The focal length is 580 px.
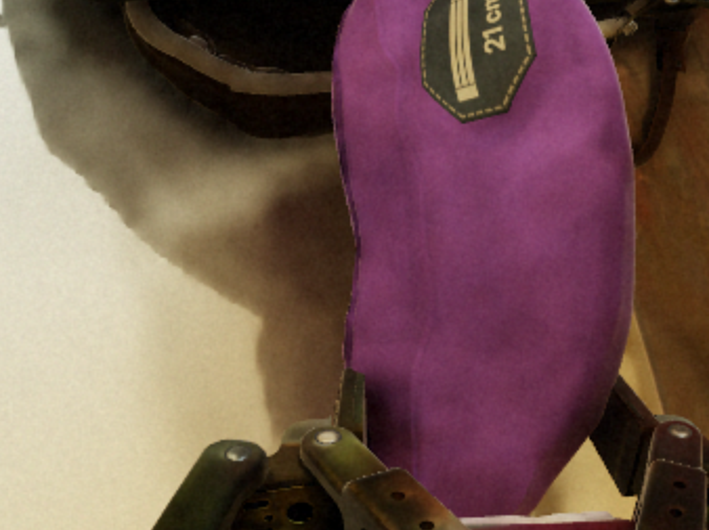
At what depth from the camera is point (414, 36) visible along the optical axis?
153mm

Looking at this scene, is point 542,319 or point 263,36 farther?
point 263,36

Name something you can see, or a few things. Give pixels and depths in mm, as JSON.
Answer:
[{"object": "purple toy", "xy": [496, 197], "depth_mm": 132}]

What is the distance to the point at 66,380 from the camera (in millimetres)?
168

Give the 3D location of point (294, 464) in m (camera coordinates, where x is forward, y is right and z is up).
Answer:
(0.117, -0.013, -0.042)

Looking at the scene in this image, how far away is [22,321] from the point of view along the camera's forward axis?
0.17 metres

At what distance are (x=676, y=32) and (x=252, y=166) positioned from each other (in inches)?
9.39

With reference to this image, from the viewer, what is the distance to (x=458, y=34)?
0.14 meters

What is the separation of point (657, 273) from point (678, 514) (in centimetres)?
25.8

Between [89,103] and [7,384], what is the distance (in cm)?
11.2

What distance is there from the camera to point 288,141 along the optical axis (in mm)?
255

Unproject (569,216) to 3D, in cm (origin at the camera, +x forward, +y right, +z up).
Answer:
(12.7, 4.9, 1.2)

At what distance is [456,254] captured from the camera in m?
0.14

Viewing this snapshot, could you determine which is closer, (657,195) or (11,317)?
(11,317)

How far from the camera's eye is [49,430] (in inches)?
6.25

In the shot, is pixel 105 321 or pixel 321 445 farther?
pixel 105 321

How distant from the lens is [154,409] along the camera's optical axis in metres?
0.18

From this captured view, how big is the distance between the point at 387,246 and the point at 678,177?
227 millimetres
